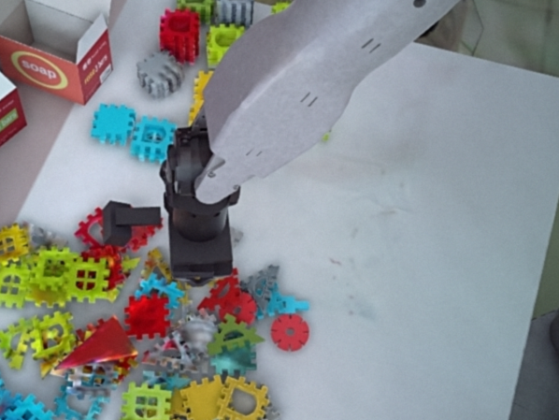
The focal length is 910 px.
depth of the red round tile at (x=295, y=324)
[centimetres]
105.4 centimeters.

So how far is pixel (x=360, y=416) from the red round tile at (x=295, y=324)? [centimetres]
12.5 centimeters.

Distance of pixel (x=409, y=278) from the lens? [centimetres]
110.1 centimeters.

